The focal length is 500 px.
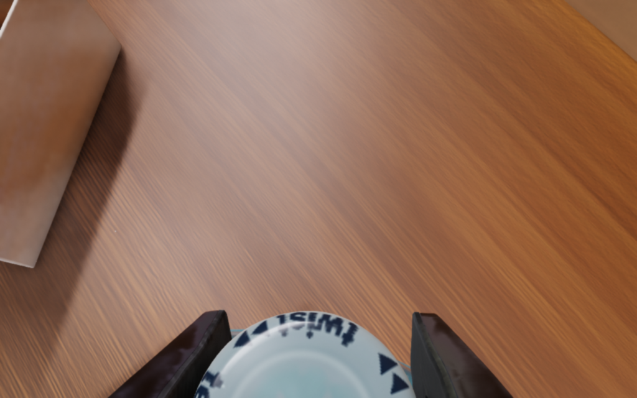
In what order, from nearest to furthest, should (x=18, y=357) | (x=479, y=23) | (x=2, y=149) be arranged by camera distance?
(x=2, y=149)
(x=18, y=357)
(x=479, y=23)

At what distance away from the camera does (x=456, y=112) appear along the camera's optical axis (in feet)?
1.164

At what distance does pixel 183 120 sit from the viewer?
37.4 centimetres

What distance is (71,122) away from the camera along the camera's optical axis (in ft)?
1.172

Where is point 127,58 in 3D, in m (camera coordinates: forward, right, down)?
(0.397, -0.150, -0.111)

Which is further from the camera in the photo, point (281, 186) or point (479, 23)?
point (479, 23)

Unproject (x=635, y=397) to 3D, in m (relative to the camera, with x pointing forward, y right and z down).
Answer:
(0.289, 0.181, 0.114)

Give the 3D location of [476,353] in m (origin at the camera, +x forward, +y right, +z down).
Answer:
(0.304, 0.095, 0.093)

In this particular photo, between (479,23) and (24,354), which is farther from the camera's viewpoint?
(479,23)

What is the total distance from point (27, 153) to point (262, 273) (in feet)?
0.551

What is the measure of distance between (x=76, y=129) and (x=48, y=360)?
160 mm

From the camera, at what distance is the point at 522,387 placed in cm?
29.6

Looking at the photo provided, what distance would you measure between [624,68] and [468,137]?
121mm

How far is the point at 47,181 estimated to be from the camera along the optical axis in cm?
34.5

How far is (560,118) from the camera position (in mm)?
346

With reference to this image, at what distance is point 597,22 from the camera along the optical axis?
36.2 centimetres

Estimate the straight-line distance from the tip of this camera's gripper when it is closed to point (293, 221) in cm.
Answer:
24.2

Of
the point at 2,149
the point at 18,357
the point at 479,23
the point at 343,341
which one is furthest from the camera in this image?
the point at 479,23

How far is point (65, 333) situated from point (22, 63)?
173 mm

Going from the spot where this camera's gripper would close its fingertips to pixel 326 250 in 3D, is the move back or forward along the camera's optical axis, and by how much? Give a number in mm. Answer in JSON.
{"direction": "forward", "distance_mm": 232}

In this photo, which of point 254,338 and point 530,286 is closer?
point 254,338

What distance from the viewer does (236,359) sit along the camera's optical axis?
7.0 centimetres

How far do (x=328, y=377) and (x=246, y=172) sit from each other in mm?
296

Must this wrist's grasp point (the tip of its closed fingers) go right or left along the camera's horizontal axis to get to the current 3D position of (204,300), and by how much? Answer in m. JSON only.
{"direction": "left", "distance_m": 0.075}

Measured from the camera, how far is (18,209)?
0.323 metres

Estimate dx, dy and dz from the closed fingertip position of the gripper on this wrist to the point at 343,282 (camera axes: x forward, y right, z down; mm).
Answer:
(225, 15, 26)
